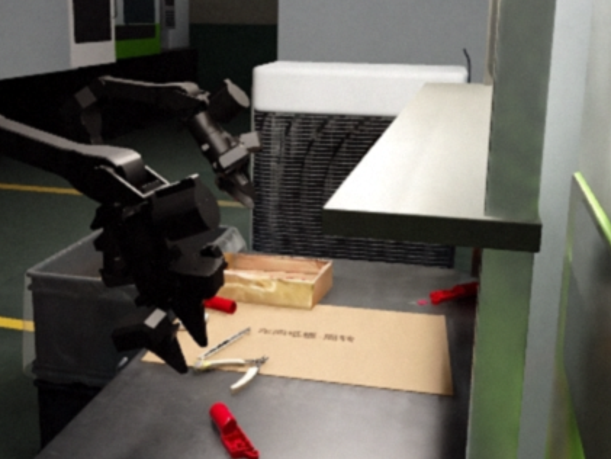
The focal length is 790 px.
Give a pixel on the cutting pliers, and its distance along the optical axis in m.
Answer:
[198, 368], 1.270 m

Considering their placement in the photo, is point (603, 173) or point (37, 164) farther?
point (37, 164)

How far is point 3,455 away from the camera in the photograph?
2.452 m

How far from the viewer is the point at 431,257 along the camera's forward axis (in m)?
2.299

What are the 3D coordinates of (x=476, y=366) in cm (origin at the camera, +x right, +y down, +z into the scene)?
(13.3, 10.7, 63.5)

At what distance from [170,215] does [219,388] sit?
0.428 metres

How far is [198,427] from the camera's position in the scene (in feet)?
3.660

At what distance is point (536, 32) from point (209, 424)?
760 mm

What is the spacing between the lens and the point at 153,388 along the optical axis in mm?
1223

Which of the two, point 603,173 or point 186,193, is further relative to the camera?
point 186,193

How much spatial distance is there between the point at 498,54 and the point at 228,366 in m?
0.850

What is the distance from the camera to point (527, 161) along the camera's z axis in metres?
0.586

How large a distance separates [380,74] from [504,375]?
1661 mm

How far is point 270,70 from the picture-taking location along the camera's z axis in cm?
225.0

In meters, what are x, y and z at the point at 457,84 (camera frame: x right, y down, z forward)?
(0.319, -0.304, 1.671)

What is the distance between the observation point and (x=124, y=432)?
1096 millimetres

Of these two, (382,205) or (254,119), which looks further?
(254,119)

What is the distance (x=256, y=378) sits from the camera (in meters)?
1.269
